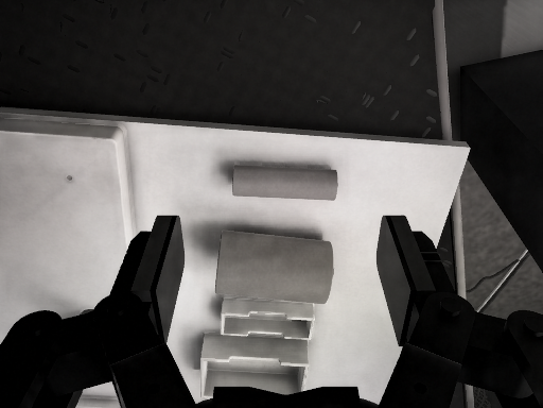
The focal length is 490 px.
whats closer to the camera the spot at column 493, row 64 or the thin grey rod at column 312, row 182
thin grey rod at column 312, row 182
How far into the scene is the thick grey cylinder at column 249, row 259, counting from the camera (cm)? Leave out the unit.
24.3
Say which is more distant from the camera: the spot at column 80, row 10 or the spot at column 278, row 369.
spot at column 278, row 369
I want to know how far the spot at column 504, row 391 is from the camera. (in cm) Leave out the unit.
12.4
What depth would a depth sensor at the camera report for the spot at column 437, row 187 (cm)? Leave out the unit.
25.2
